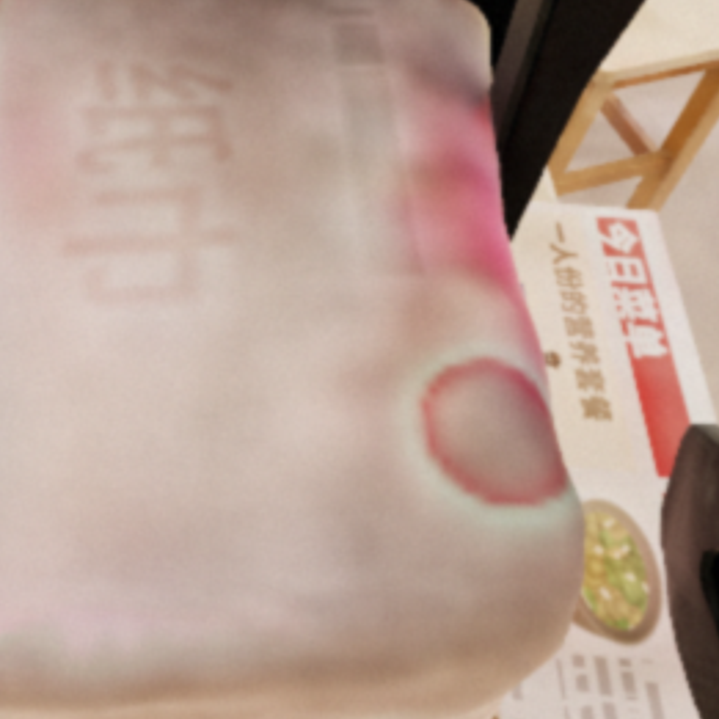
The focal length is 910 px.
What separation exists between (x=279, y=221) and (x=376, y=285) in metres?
0.013

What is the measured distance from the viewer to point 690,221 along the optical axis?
1.504m

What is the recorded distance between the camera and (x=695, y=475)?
0.310 ft

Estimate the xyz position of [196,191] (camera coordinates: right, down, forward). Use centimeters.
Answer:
(-1.8, -1.9, 9.9)

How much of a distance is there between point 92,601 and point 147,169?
0.158 feet

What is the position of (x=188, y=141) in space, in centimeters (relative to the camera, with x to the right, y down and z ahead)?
(-2.0, -2.6, 10.3)

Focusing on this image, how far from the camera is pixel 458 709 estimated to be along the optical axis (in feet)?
0.318

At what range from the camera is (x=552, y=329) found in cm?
41.2

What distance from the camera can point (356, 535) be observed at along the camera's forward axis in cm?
8.1

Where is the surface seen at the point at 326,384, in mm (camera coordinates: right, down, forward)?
(-4, 2, 88)

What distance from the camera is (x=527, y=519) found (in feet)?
0.276

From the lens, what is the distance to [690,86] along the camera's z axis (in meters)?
1.668

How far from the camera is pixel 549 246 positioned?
435 millimetres

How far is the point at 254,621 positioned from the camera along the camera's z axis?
80 millimetres

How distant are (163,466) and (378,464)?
19mm
